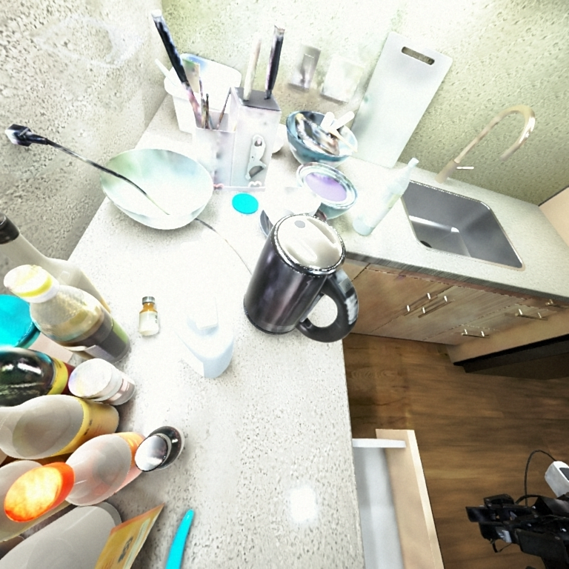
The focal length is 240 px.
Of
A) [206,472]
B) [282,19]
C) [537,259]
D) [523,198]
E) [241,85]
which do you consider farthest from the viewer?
[523,198]

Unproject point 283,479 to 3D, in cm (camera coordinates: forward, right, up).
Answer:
(41.0, -0.2, -33.5)

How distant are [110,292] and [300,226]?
0.41 meters

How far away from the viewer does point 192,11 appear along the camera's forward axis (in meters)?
0.73

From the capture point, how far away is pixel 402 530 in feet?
1.71

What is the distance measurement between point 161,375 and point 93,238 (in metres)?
0.34

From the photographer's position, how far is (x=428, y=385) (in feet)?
5.09

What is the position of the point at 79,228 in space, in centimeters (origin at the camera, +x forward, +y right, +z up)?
(51.0, -43.7, 11.9)

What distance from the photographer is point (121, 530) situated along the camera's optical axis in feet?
0.81

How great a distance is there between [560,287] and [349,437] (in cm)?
114.5

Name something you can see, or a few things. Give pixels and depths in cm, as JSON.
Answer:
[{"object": "white cutting board", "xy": [378, 119], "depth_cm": 92.1}, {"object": "pale bottle", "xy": [364, 219], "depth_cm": 73.9}, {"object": "cyan knife", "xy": [173, 561], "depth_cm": 32.2}, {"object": "cabinet door", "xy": [441, 319], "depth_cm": 128.1}, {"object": "electric kettle", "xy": [280, 275], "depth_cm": 36.3}]

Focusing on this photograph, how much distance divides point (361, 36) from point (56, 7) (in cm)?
80.7

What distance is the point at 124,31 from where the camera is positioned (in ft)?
1.82

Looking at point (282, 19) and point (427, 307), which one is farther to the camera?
point (427, 307)

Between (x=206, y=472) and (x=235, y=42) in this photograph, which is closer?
(x=206, y=472)

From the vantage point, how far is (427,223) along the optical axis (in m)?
1.24

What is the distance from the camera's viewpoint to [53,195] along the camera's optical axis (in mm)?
425

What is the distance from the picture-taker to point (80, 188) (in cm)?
49.2
